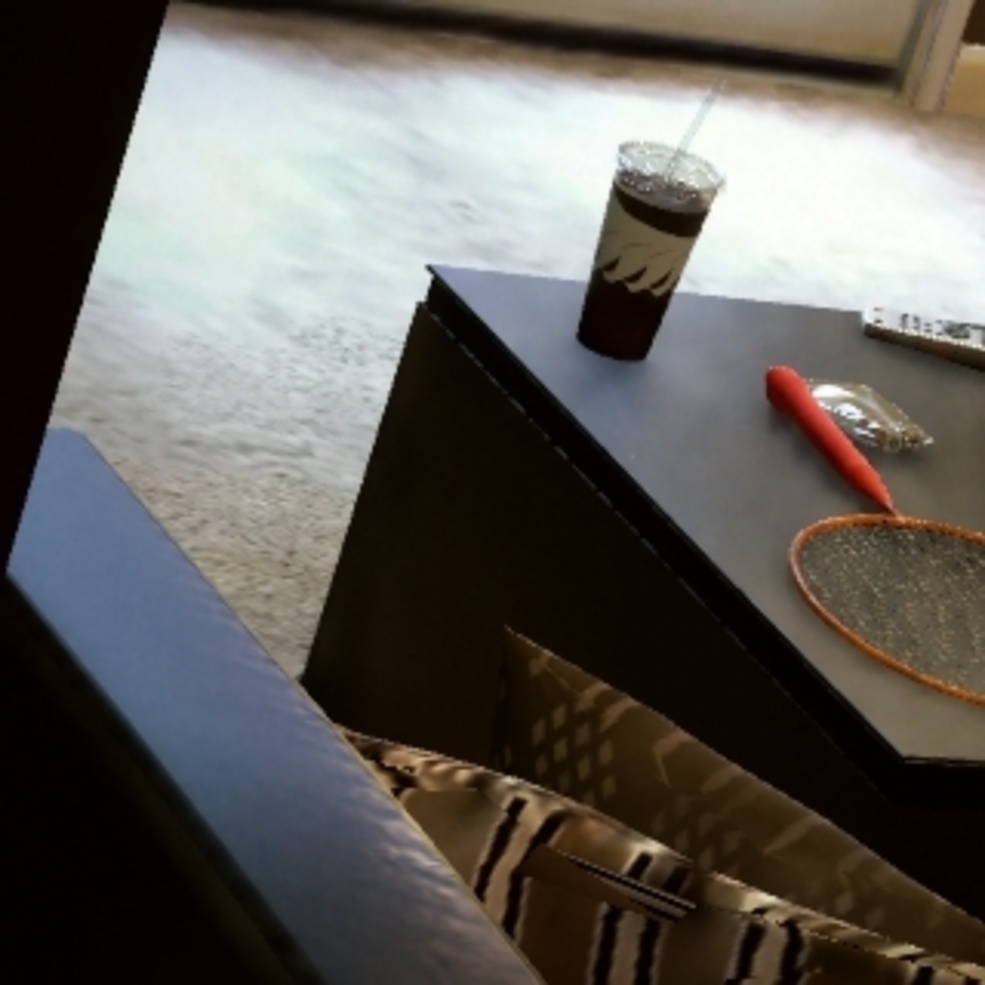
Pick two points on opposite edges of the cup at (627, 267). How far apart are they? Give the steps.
Real size ≈ 6.8 cm
Endpoints: (594, 256), (676, 285)
Size in the image = √((676 - 594)² + (285 - 256)²) = 87 px
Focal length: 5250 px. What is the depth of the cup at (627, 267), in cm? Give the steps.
Distance = focal length × real size / size in the image = 5250 × 6.8 / 87 = 410.3 cm
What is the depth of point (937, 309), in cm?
574.6
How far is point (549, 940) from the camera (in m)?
2.600
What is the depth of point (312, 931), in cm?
225.1
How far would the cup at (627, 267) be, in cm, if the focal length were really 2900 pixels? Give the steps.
Distance = focal length × real size / size in the image = 2900 × 6.8 / 87 = 226.7 cm
